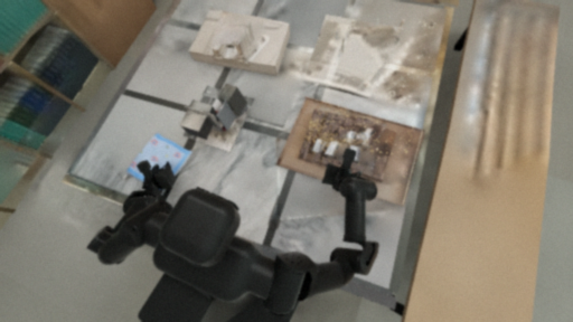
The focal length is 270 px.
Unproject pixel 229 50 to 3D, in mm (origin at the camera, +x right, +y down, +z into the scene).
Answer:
(-337, -658, 1614)

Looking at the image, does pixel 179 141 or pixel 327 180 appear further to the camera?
pixel 179 141

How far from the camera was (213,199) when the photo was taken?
24.73 inches

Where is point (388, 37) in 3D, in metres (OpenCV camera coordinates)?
(0.580, -0.701, 1.534)

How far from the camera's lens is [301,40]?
168.5 centimetres

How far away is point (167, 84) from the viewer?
5.485ft

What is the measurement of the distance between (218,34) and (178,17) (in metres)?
0.545

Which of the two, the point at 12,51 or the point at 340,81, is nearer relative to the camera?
the point at 340,81

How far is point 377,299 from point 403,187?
0.517m

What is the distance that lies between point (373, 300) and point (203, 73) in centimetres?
153.5

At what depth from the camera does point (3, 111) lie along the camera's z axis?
180.8cm

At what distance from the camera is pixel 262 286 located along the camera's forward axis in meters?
0.681

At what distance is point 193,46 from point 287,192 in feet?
3.486

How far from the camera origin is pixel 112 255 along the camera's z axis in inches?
34.09

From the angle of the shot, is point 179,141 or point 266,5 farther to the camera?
point 266,5

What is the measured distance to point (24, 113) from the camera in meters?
1.879

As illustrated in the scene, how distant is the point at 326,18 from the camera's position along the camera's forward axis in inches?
67.73

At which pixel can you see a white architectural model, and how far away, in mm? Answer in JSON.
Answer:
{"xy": [224, 49], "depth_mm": 1597}
